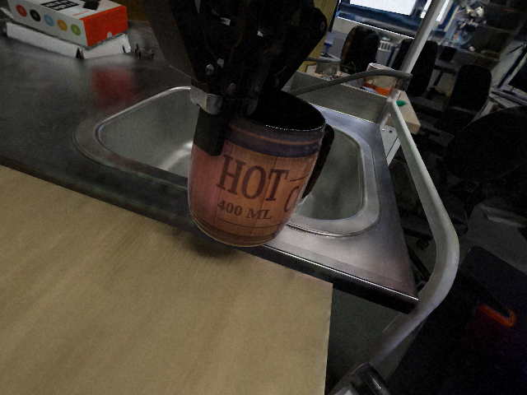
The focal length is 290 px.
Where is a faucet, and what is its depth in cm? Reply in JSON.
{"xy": [403, 83], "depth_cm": 52.8}
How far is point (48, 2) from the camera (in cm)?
60.4
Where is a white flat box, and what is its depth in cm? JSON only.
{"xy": [66, 47], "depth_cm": 62.7}
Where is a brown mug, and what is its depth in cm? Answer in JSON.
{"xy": [284, 139], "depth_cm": 17.4}
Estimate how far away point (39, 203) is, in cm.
27.9
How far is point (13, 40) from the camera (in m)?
0.636
